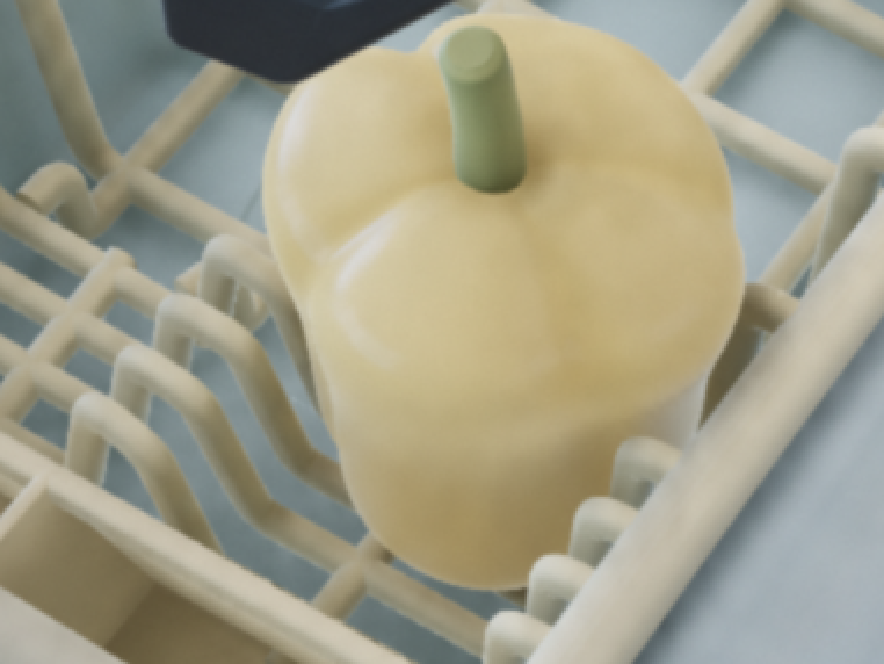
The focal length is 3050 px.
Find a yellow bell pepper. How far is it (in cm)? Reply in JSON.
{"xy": [483, 203], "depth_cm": 31.3}
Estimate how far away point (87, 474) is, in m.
0.351
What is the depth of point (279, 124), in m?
0.324
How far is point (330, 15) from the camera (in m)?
0.240
